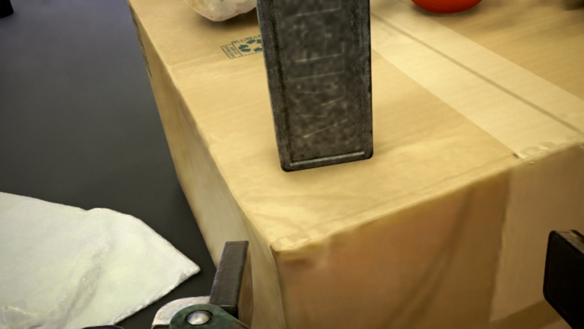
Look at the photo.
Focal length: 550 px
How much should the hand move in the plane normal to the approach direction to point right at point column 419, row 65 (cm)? right 6.1 centimeters, up 3.2 centimeters
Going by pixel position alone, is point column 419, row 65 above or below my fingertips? above
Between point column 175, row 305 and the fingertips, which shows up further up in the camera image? the fingertips
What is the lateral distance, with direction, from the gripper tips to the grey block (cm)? left 0.7 centimeters
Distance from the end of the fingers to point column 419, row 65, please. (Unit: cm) 23.6 centimeters
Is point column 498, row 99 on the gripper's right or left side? right
